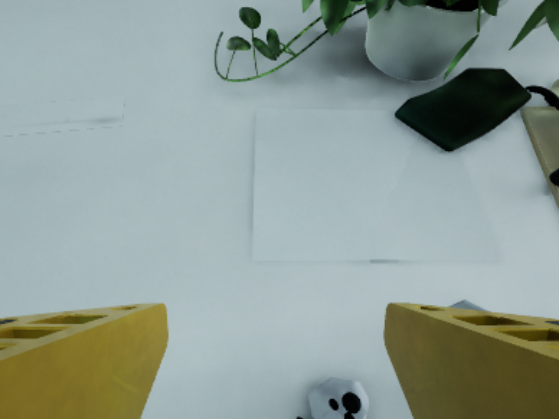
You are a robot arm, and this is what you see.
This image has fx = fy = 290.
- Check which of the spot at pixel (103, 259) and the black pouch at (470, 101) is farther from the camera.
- the black pouch at (470, 101)
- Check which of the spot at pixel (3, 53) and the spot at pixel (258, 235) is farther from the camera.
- the spot at pixel (3, 53)
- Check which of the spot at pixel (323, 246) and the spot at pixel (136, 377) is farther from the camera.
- the spot at pixel (323, 246)
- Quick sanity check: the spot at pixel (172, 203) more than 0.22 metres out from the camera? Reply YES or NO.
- YES
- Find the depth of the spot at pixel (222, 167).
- 0.388 metres
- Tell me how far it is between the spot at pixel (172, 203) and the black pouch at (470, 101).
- 0.432 metres
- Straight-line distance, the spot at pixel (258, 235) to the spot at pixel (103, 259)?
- 0.178 metres
